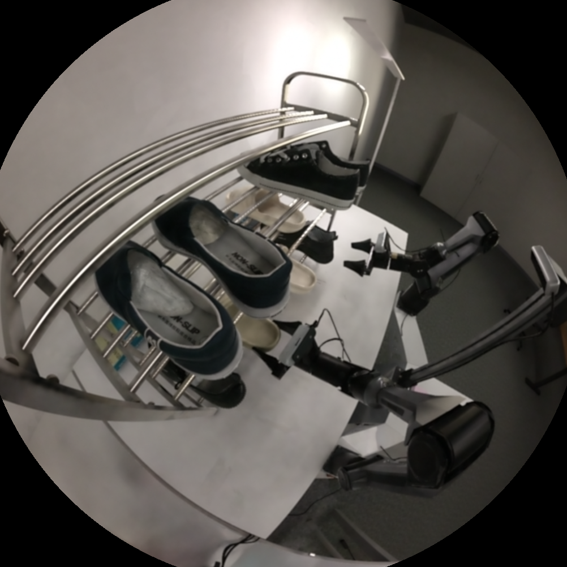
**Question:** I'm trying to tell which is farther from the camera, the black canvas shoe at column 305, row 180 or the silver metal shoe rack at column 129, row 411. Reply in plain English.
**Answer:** Looks like the black canvas shoe.

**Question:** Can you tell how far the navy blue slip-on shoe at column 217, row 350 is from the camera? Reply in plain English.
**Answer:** Estimated at 141 mm.

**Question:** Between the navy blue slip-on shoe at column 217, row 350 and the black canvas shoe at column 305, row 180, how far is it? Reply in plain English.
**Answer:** They're about 331 mm apart.

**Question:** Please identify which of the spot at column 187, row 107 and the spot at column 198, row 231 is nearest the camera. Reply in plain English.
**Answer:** Pretty sure it's the spot at column 198, row 231.

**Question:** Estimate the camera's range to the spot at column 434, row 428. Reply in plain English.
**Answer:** 129 mm from the camera.

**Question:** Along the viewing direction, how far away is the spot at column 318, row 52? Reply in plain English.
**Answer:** Roughly 611 mm.

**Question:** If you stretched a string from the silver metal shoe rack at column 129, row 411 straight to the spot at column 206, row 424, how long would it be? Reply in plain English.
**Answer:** roughly 396 mm

